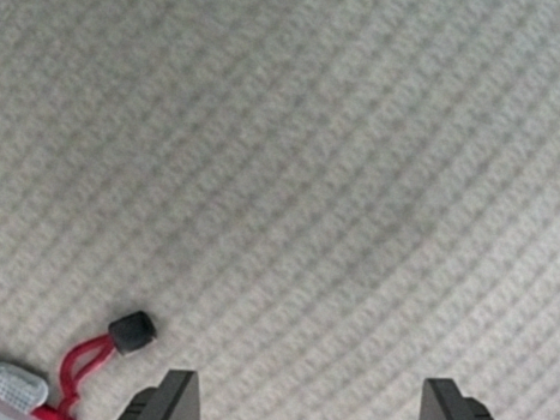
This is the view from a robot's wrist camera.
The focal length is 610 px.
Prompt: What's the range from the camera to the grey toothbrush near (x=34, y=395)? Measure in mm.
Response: 220 mm

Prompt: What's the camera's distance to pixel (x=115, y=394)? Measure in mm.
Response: 236 mm

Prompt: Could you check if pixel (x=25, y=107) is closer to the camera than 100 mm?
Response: no

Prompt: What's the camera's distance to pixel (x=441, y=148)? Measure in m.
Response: 0.217 m

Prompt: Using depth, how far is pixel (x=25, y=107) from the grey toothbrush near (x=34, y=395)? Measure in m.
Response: 0.112 m

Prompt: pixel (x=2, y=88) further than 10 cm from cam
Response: yes

